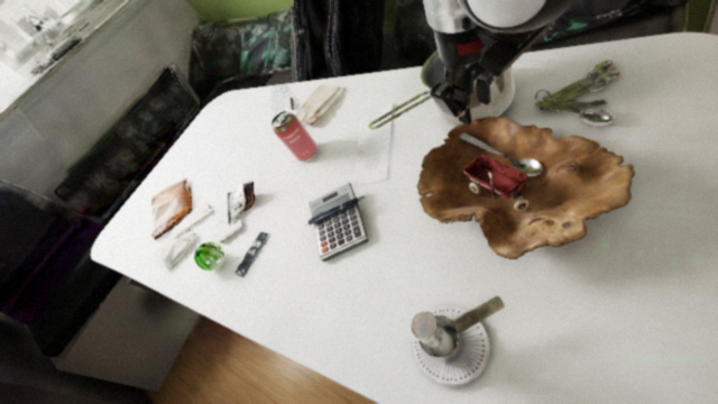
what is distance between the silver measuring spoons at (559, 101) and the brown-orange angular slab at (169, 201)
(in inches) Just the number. 41.0
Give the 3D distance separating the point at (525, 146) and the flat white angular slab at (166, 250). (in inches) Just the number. 34.9
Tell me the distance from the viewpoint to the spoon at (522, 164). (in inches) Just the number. 23.2
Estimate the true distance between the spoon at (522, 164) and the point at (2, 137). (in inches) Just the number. 79.1
